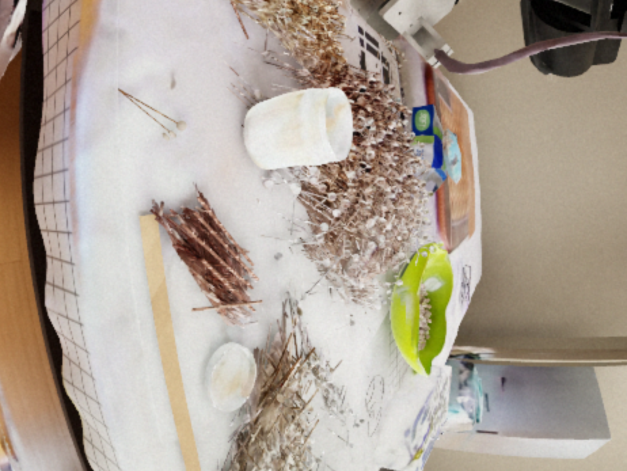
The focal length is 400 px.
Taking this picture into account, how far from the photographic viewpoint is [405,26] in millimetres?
240

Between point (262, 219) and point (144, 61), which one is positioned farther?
point (262, 219)

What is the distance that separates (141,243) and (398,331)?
19.18 inches

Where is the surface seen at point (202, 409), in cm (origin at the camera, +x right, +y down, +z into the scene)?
(-8.6, 14.2, 29.1)

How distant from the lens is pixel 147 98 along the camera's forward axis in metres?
0.248

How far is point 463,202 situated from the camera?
1263 mm

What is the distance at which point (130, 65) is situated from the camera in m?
0.236

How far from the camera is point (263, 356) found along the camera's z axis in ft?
1.190

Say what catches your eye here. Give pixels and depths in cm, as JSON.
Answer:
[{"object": "white packet", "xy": [401, 426], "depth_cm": 67.1}, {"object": "white table sheet", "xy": [192, 16], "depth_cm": 27.4}]

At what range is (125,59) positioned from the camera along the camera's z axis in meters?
0.232

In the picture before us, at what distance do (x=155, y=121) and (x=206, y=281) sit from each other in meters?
0.123

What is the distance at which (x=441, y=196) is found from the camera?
926 mm

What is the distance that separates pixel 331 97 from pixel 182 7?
0.147 meters

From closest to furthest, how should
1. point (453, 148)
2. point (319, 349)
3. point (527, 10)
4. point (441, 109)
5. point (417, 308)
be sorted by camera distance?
1. point (527, 10)
2. point (319, 349)
3. point (417, 308)
4. point (453, 148)
5. point (441, 109)

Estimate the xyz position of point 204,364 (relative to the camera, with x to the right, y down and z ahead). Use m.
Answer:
(-0.084, 0.103, 0.294)

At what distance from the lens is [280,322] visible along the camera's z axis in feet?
1.267

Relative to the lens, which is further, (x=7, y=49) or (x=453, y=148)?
(x=453, y=148)

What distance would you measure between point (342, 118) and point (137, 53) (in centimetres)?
18.2
